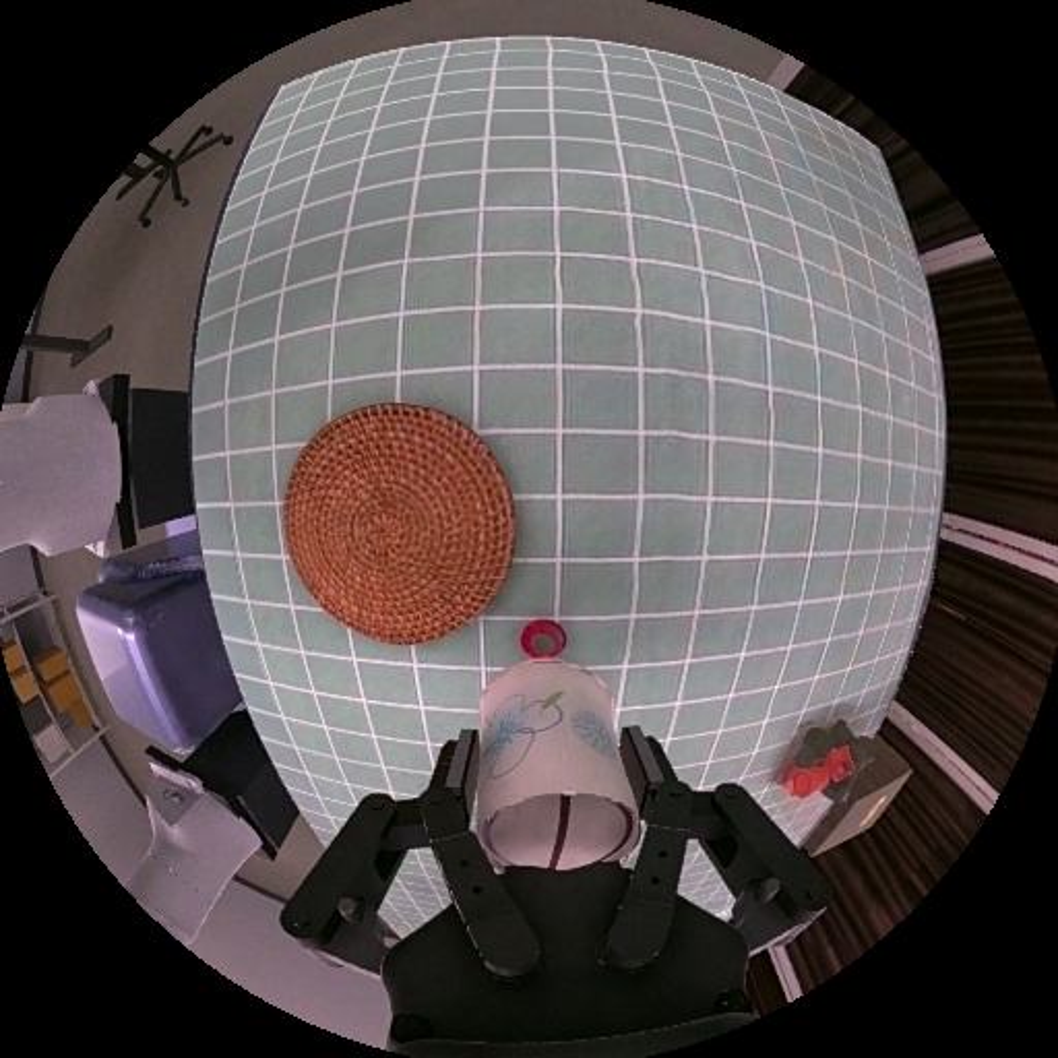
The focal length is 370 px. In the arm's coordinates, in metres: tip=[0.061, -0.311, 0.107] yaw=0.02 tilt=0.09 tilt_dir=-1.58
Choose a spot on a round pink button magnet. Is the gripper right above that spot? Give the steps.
Round pink button magnet: at (534, 633)
Where the gripper would land: (543, 645)
Offset right in the image ≈ -0.006 m
Offset up in the image ≈ 0.007 m
Image right, in the arm's axes = (cos(yaw), sin(yaw)) = (cos(0.02), sin(0.02)) = (1.000, 0.020)
Image up, in the arm's axes = (-sin(yaw), cos(yaw)) = (-0.020, 1.000)
Move = offset right × image right + offset up × image up = -0.006 × (1.000, 0.020) + 0.007 × (-0.020, 1.000) = (-0.006, 0.007) m
New position = tip + move = (0.061, -0.311) + (-0.006, 0.007) = (0.055, -0.304) m
Length of the move = √((-0.006)² + 0.007²) = 0.009 m
Lined up (within 0.02 m)? 0.009 < 0.02, so yes
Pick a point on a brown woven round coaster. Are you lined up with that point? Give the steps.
Brown woven round coaster: at (443, 513)
Where the gripper would land: (543, 645)
Offset right in the image ≈ -0.058 m
Offset up in the image ≈ 0.083 m
Image right, in the arm's axes = (cos(yaw), sin(yaw)) = (cos(0.02), sin(0.02)) = (1.000, 0.020)
Image up, in the arm's axes = (-sin(yaw), cos(yaw)) = (-0.020, 1.000)
Move = offset right × image right + offset up × image up = -0.058 × (1.000, 0.020) + 0.083 × (-0.020, 1.000) = (-0.060, 0.082) m
New position = tip + move = (0.061, -0.311) + (-0.060, 0.082) = (0.001, -0.229) m
Length of the move = √((-0.060)² + 0.082²) = 0.102 m
Lined up (within 0.02 m)? 0.102 ≥ 0.02, so no
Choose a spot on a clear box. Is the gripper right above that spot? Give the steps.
Clear box: at (852, 780)
Where the gripper would land: (543, 645)
Offset right in the image ≈ 0.259 m
Offset up in the image ≈ -0.121 m
Image right, in the arm's axes = (cos(yaw), sin(yaw)) = (cos(0.02), sin(0.02)) = (1.000, 0.020)
Image up, in the arm's axes = (-sin(yaw), cos(yaw)) = (-0.020, 1.000)
Move = offset right × image right + offset up × image up = 0.259 × (1.000, 0.020) + (-0.121) × (-0.020, 1.000) = (0.261, -0.116) m
New position = tip + move = (0.061, -0.311) + (0.261, -0.116) = (0.322, -0.427) m
Length of the move = √(0.261² + (-0.116)²) = 0.286 m
Lined up (within 0.02 m)? 0.286 ≥ 0.02, so no
